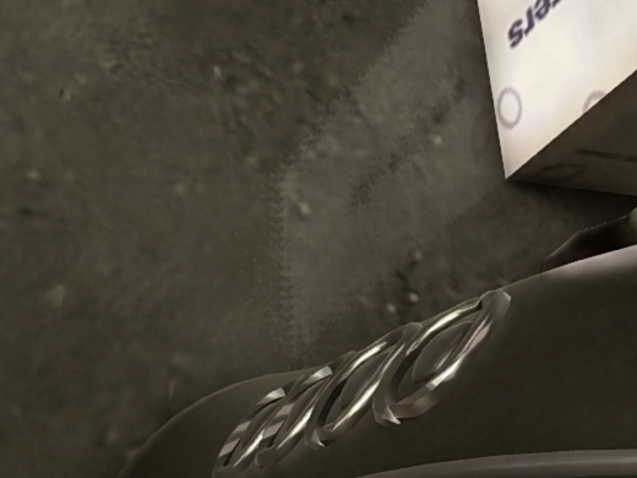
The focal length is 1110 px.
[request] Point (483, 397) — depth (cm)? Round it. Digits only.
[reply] 11
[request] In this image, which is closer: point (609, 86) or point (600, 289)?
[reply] point (600, 289)
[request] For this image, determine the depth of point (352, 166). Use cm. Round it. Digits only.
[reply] 26
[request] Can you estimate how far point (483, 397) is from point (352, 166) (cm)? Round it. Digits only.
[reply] 15
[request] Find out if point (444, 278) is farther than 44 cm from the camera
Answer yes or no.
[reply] No.
